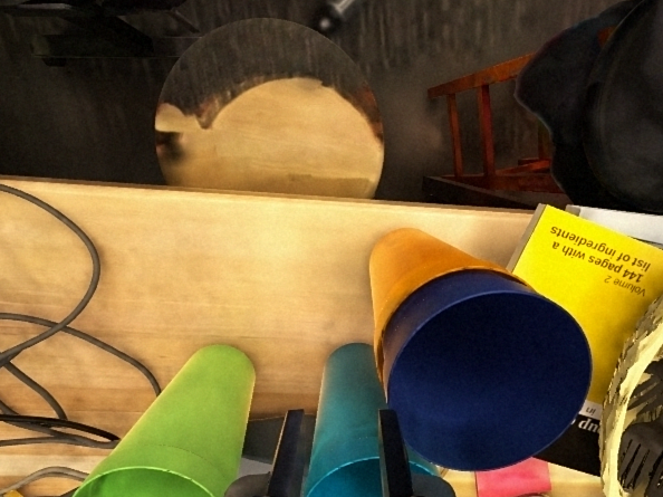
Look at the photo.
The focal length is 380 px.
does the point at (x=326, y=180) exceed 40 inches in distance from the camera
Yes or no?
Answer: No.
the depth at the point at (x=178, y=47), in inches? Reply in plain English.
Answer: In this image, the depth of the point at (x=178, y=47) is roughly 43.1 inches.
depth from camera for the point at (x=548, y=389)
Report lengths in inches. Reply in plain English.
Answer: The point at (x=548, y=389) appears at a camera distance of 6.7 inches.
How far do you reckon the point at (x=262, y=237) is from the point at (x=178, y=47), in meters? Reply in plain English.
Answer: A string stretched from the point at (x=262, y=237) to the point at (x=178, y=47) would measure 1.007 meters.
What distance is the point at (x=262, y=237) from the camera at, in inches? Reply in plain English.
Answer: The depth of the point at (x=262, y=237) is 12.5 inches.
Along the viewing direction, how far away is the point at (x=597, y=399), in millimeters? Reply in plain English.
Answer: Relative to the camera, the point at (x=597, y=399) sits at a depth of 282 millimeters.
